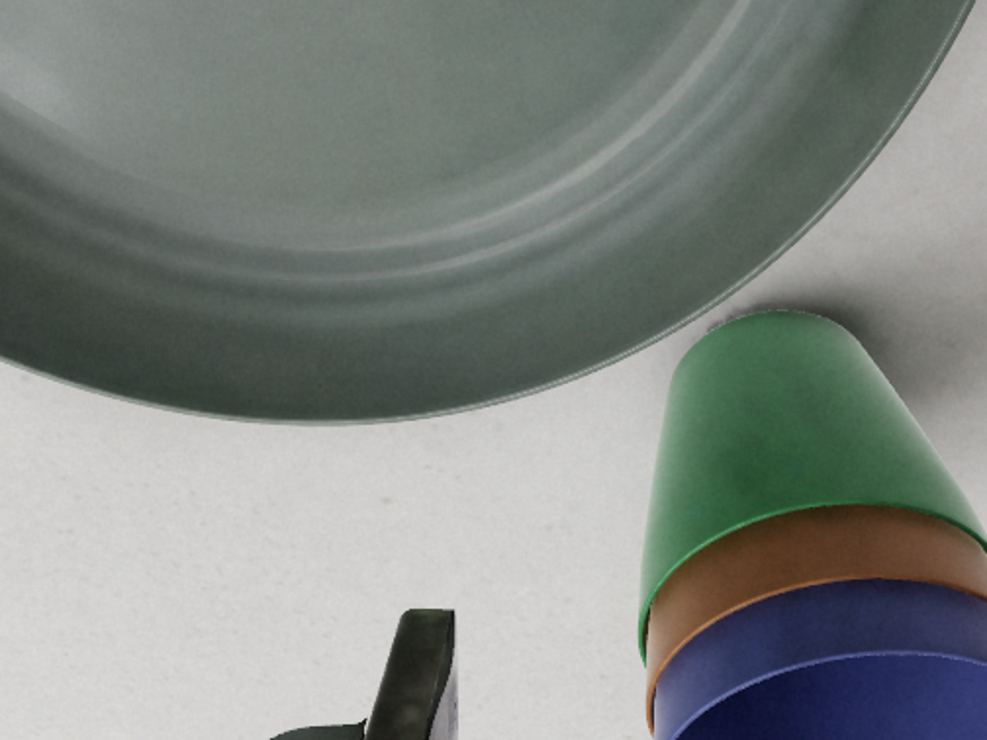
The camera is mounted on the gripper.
Q1. Which side of the fingers is the orange cup near [680, 603] on, and how far over?
A1. 0.5 centimetres left

Q2. What lateral correction lines the TCP up with the blue cup near [952, 717]?
A2. 5.6 centimetres right

Q3. Measure the sideways offset of the point at [662, 190] from the jaws.
A3. 0.7 centimetres left

Q4. How far must the jaws travel forward to reach the level of the green cup near [743, 406]?
A4. approx. 9.6 centimetres

